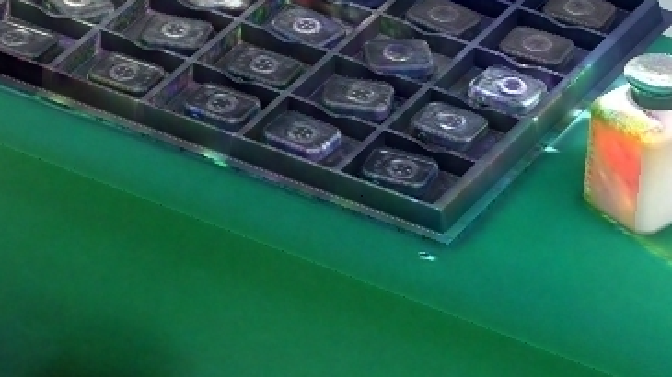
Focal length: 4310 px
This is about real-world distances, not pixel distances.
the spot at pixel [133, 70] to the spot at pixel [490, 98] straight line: 0.25 metres
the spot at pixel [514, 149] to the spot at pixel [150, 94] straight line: 0.25 metres
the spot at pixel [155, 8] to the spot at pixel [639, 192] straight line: 0.42 metres
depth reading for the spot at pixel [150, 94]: 2.94 metres
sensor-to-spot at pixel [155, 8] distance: 3.06 metres
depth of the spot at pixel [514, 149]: 2.92 metres
